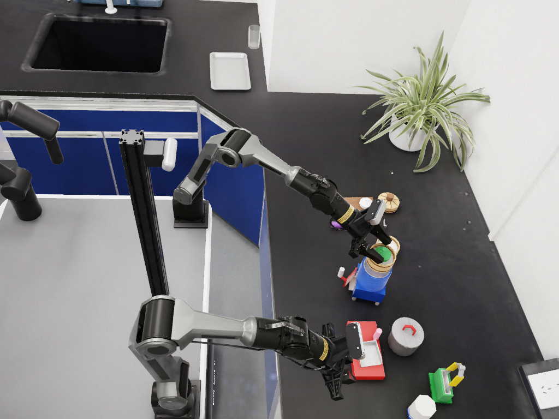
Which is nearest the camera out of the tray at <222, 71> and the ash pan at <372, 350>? ash pan
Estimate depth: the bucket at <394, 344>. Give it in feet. 4.3
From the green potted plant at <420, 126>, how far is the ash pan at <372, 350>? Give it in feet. 2.5
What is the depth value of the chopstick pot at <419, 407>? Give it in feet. 3.9
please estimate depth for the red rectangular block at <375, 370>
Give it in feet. 4.2
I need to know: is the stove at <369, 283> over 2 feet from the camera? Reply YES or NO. YES
